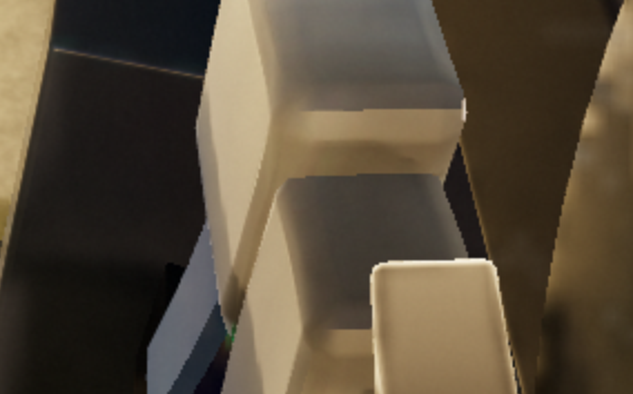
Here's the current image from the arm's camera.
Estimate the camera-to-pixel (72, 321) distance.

40.5 inches

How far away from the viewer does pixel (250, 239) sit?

9.3 inches

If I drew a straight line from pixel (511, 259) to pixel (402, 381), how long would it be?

14.2 inches

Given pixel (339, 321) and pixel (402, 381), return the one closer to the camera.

pixel (402, 381)

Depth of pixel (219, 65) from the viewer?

10.3 inches

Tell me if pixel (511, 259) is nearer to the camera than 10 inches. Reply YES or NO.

NO

